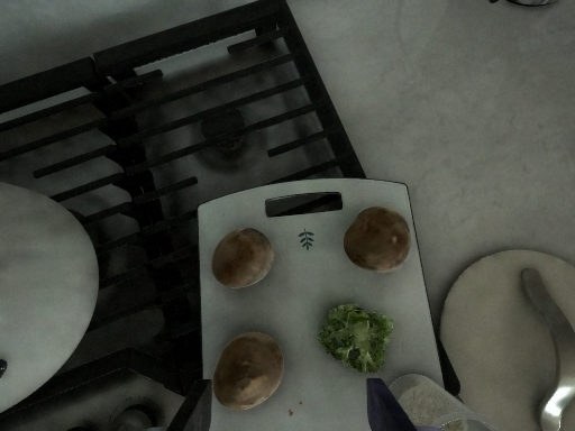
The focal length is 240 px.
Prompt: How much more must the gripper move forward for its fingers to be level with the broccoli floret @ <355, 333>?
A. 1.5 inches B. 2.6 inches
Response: B

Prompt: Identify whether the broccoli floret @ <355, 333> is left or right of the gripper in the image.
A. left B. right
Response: B

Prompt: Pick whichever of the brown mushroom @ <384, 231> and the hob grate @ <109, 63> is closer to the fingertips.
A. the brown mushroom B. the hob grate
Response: A

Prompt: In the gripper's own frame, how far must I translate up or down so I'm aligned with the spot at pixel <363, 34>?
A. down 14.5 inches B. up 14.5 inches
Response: B

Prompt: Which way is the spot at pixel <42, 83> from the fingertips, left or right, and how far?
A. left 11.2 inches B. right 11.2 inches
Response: A

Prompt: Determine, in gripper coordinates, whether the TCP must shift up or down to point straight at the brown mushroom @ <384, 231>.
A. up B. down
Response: A

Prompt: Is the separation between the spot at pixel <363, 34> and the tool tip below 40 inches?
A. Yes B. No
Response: A

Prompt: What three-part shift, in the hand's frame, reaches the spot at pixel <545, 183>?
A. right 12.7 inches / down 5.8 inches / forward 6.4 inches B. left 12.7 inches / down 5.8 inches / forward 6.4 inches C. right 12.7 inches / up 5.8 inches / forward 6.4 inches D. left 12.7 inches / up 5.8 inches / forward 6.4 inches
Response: C

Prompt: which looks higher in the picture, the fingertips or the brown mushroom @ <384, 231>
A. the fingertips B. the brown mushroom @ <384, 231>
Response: B

